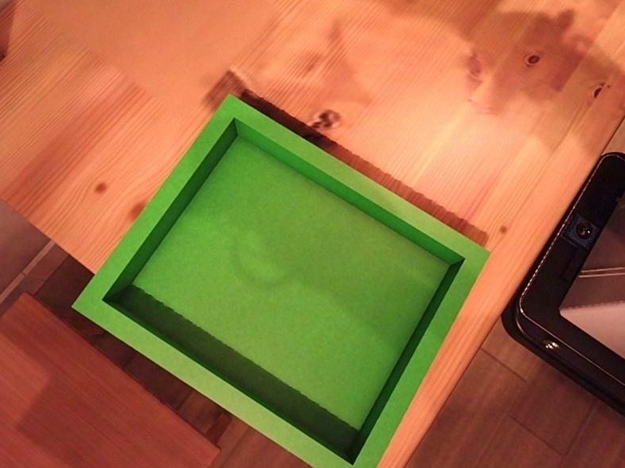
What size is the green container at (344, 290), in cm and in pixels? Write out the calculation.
True size ≈ 35.6 cm
Edges: (153, 195), (425, 375)
Apparent size = √((425 - 153)² + (375 - 195)²) = 326 px
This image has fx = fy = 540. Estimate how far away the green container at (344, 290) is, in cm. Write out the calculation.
Distance from the camera = focal length × true size / apparent size = 540 × 35.6 / 326 = 59.0 cm
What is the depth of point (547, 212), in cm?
69.8
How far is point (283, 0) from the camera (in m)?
0.752
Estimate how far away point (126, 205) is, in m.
0.664
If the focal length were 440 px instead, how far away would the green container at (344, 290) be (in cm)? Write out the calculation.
Distance from the camera = focal length × true size / apparent size = 440 × 35.6 / 326 = 48.0 cm
